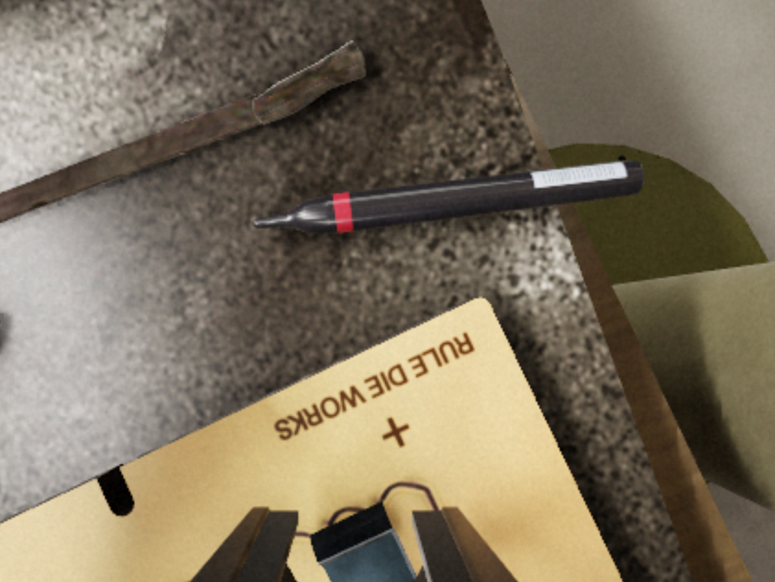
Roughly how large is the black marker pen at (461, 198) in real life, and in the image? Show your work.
Physical span ~ 12.4 cm
Edge pixels: (252, 223), (643, 177)
Span in the image = sqrt((643 - 252)**2 + (223 - 177)**2) = 394 px
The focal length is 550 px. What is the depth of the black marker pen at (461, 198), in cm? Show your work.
Depth = focal length * physical span / span in the image = 550 * 12.4 / 394 = 17.3 cm
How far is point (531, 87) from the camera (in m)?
1.189
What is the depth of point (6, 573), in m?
0.165
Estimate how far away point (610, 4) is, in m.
1.191
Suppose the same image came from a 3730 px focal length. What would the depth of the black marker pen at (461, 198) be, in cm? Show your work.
Depth = focal length * physical span / span in the image = 3730 * 12.4 / 394 = 117.4 cm
